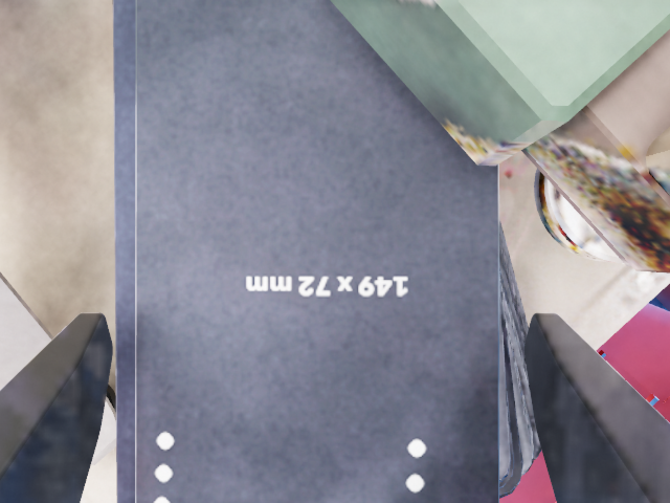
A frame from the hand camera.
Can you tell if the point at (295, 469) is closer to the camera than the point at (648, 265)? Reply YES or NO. NO
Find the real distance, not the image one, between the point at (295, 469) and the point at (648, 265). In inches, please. Best guess: 2.9 inches.
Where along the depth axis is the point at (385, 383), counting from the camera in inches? It's roughly 5.4 inches from the lens.
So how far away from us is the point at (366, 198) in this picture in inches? 5.4 inches or so.
